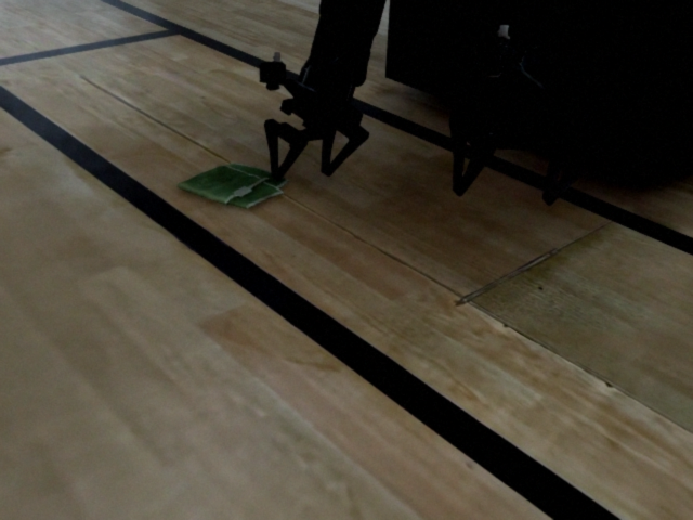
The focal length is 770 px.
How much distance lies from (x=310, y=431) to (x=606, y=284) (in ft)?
1.324

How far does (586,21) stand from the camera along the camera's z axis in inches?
29.73

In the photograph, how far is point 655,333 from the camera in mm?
786

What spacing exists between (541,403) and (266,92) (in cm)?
85.4

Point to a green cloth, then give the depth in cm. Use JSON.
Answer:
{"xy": [213, 182], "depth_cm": 102.6}

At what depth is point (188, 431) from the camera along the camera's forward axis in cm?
64.3

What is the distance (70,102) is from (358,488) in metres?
0.941

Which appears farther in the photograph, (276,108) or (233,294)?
(276,108)

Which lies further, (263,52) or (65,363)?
(263,52)

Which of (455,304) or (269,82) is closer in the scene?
(455,304)

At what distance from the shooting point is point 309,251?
0.899m

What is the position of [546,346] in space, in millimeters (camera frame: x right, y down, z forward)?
(197, 85, 761)

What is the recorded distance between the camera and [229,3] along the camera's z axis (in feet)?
6.238

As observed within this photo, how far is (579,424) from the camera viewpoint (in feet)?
2.191

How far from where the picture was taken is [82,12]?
5.846ft

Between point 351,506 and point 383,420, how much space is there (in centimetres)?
9.8

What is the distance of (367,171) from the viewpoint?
109.4 centimetres

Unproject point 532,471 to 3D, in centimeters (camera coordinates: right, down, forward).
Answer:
(14.9, 17.0, 61.9)
